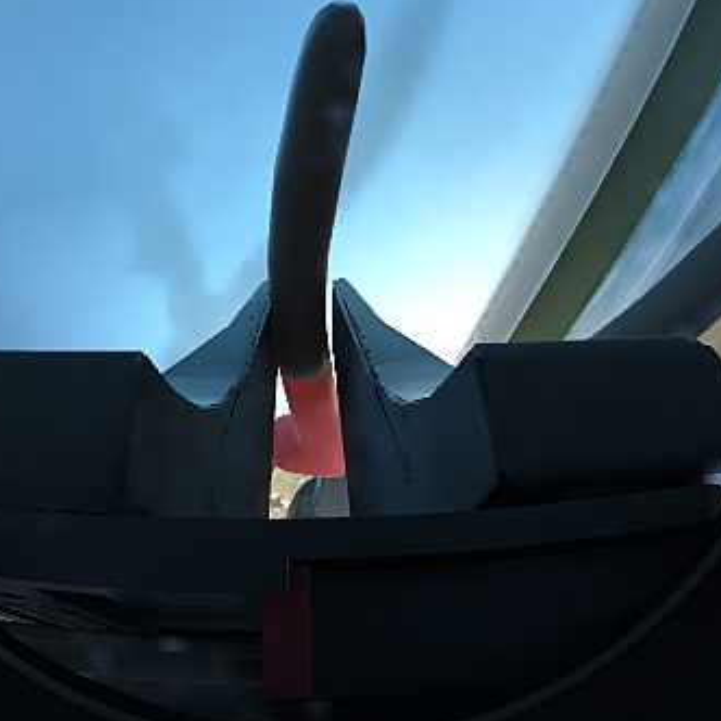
The camera sees the red handled pliers at pixel column 318, row 96 at a depth of 0.089 meters.
Straight-line distance, the surface at column 140, row 424 to the red handled pliers at pixel column 318, row 96: 0.065 meters.
Measured from the camera, the surface at column 335, row 591 is 0.035 meters away.
The depth of the surface at column 285, row 287 is 0.120 meters.
The camera is separated from the surface at column 685, row 242 by 0.215 meters.
Seen from the camera, the surface at column 600, row 226 lies at a depth of 0.226 meters.
Of the surface at column 140, row 424 and the surface at column 717, row 31, the more remote from the camera is the surface at column 717, row 31.
The camera's distance to the surface at column 283, row 157 comes out to 0.099 meters.
